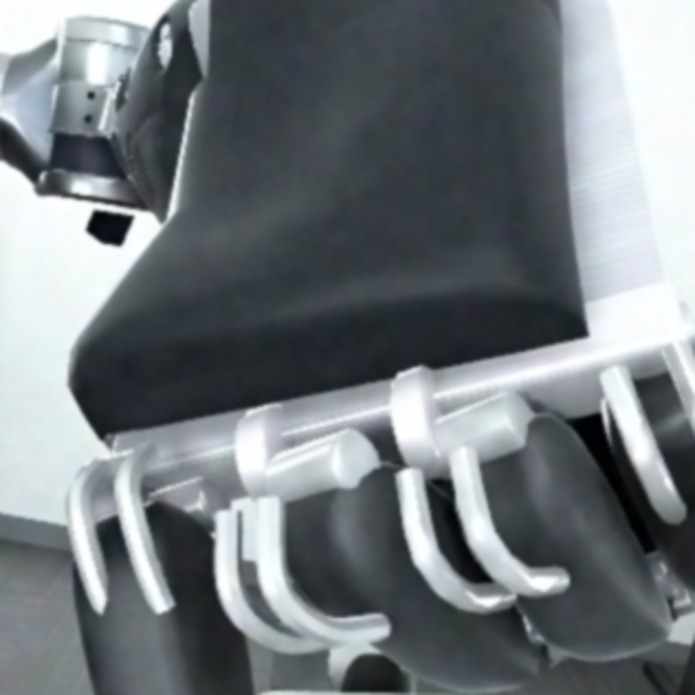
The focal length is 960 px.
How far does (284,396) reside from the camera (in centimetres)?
11.5

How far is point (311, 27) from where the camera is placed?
0.145m

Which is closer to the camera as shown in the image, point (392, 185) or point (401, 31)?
point (392, 185)

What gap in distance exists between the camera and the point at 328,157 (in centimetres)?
12.1

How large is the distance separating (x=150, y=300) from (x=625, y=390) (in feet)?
0.181

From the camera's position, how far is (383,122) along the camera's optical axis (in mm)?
118

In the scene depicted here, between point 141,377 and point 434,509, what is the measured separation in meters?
0.038

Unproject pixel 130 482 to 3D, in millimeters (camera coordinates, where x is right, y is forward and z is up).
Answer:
(-23, 108, -15)

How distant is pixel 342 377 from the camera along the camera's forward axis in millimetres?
111

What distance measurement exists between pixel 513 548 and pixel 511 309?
2.5 cm

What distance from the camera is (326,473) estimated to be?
3.92 inches

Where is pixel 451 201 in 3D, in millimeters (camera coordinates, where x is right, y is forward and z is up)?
(11, 103, 16)

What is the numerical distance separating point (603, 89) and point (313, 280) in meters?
0.052

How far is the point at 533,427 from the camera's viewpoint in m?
0.100

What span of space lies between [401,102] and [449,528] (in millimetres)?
52

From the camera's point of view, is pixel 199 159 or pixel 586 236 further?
pixel 199 159

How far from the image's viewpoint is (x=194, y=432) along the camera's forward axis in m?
0.120

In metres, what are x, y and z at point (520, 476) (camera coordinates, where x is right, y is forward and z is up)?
(0.018, 0.098, -0.013)

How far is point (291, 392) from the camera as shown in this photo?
114 mm
